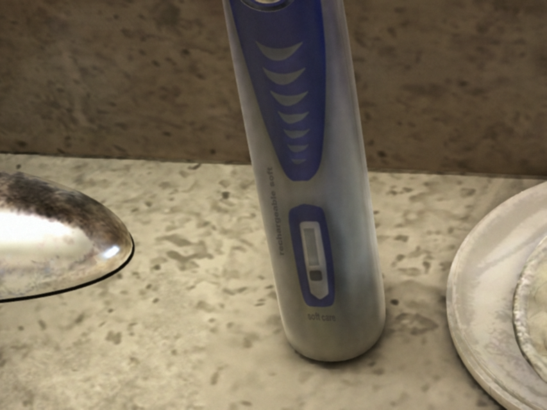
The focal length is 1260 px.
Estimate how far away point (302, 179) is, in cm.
28.7
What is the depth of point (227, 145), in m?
0.389
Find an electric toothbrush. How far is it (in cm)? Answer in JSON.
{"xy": [281, 42], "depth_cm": 26.1}
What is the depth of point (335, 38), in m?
0.265
